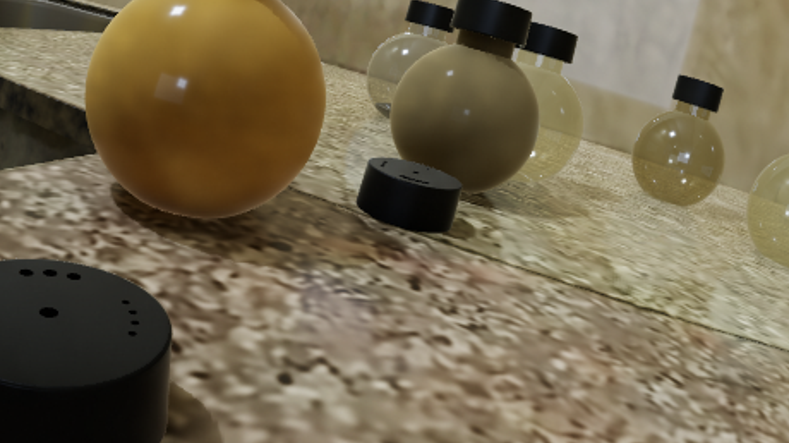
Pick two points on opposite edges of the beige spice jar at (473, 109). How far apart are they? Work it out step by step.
Actual size ≈ 7.6 cm
Edges: (405, 72), (535, 143)
Size in pixels = √((535 - 405)² + (143 - 72)²) = 148 px
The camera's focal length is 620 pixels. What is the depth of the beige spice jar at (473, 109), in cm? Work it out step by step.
Distance = focal length × actual size / size in pixels = 620 × 7.6 / 148 = 31.8 cm
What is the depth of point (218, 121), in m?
0.165
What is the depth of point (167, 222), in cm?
18.2
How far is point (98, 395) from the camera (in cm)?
7.2
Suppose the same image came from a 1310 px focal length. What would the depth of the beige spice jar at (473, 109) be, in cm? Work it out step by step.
Distance = focal length × actual size / size in pixels = 1310 × 7.6 / 148 = 67.3 cm
